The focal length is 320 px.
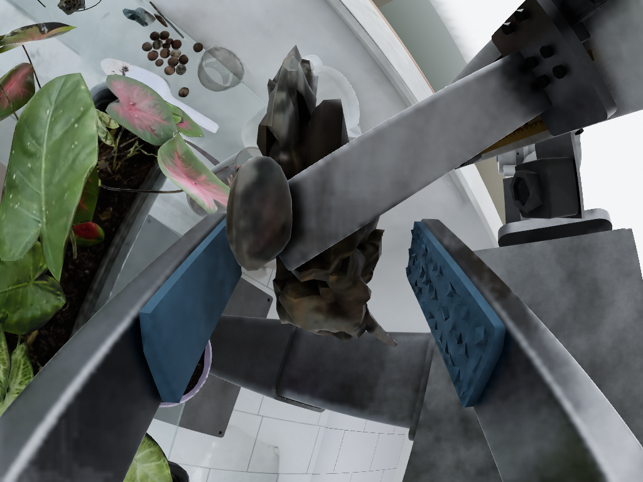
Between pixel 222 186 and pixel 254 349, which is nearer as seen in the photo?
pixel 222 186

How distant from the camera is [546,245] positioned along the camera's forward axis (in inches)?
11.63

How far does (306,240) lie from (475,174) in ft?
2.93

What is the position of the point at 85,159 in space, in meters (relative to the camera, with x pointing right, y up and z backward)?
(-0.144, 0.050, -0.157)

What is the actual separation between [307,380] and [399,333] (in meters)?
0.15

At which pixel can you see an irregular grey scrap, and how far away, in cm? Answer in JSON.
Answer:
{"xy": [137, 15], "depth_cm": 46.5}

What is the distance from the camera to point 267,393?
47.3 cm

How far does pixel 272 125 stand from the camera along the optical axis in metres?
0.08

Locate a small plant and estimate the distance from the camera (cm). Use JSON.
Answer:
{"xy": [73, 5], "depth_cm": 35.2}

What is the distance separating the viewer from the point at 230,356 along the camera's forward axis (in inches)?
22.93

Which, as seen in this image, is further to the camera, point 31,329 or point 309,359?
point 309,359

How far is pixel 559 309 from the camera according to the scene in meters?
0.25

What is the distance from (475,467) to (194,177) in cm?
36.6

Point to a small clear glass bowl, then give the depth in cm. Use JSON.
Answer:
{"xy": [221, 74], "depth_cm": 62.3}

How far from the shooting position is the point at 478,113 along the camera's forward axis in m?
0.07

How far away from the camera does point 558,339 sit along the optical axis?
0.780ft

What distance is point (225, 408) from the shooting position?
3.240 feet

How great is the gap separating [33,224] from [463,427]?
0.39 meters

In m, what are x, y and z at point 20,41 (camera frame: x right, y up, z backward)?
(-0.259, 0.172, -0.151)
